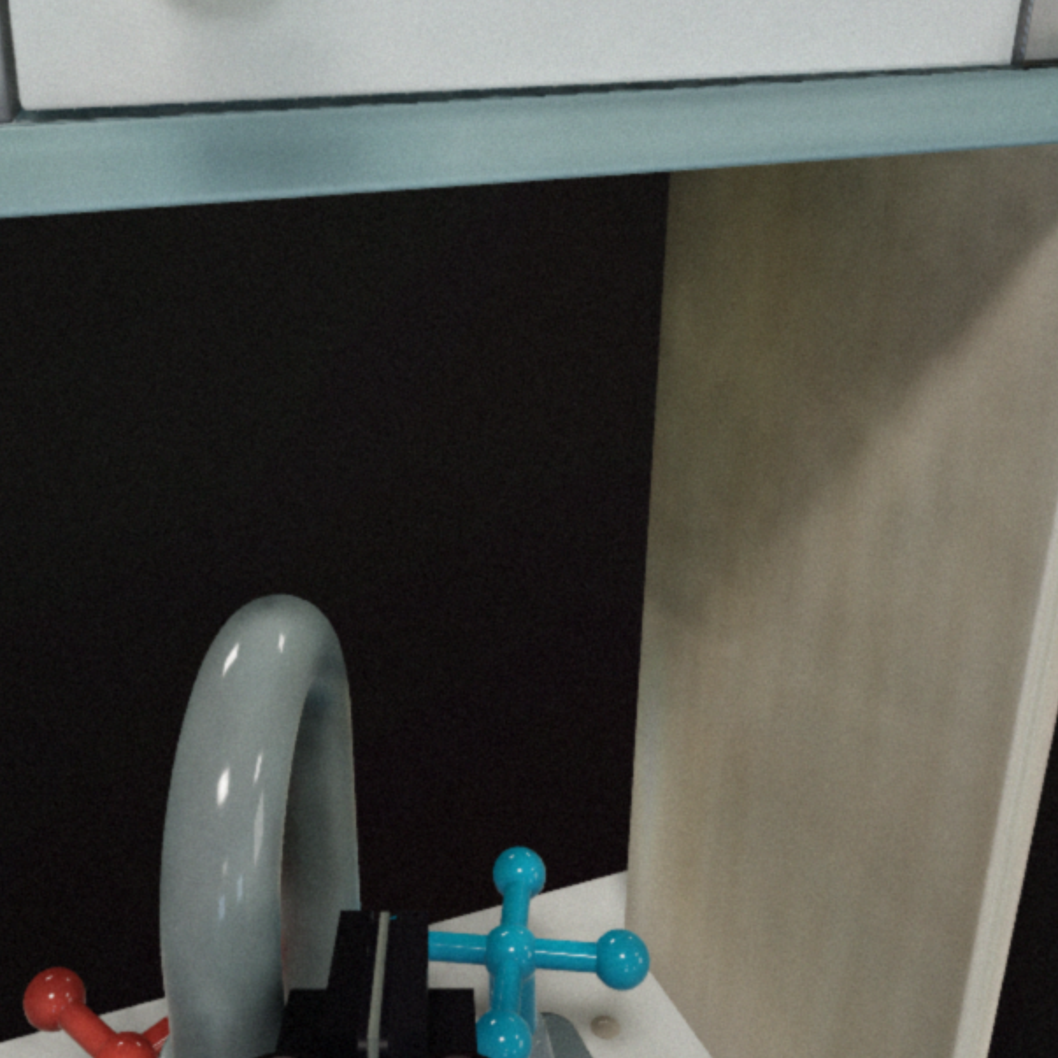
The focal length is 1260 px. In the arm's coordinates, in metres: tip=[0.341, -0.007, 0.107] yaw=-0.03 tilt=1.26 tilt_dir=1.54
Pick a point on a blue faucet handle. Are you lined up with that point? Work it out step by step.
Blue faucet handle: pixel (621, 958)
Spot straight below the gripper: below the image
Offset right in the image ≈ 0.048 m
Offset up in the image ≈ 0.057 m
Image right, in the arm's axes = (cos(yaw), sin(yaw)) = (cos(-0.03), sin(-0.03)) = (1.000, -0.030)
Image up, in the arm's axes = (-sin(yaw), cos(yaw)) = (0.030, 1.000)
Move = offset right × image right + offset up × image up = 0.048 × (1.000, -0.030) + 0.057 × (0.030, 1.000) = (0.050, 0.056) m
New position = tip + move = (0.341, -0.007) + (0.050, 0.056) = (0.391, 0.049) m
Length of the move = √(0.050² + 0.056²) = 0.075 m
Lined up (within 0.02 m)? 0.075 ≥ 0.02, so no
